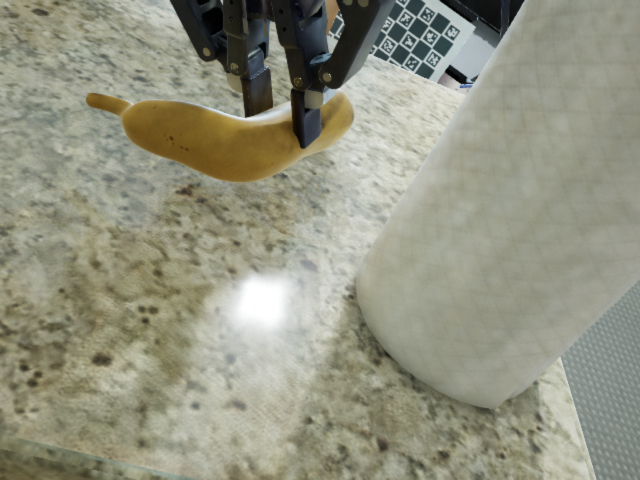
For my depth test, please say which of point <610, 453> and point <53, 326> is the farther object.
Answer:
Point <610, 453>
For my depth test, please say which of point <477, 60> and point <346, 275> is the farther object.
Answer:
Point <477, 60>
For my depth test, please say which of point <55, 87> and point <126, 260> is the farther object.
Answer:
Point <55, 87>
the depth at point <394, 302>? (Unit: centimetres)
Answer:
40.1 centimeters
Measure point <53, 326> to point <610, 453>, straight line. (Unit: centimetres)
Answer:
191.7 centimeters
I'd like to know the distance between point <126, 260> and point <477, 60>. (Unit: centimetres)
Answer:
118.8 centimeters
How far is point <55, 87> away from point <394, 302>? (Unit: centimetres)
Answer:
25.7 centimeters
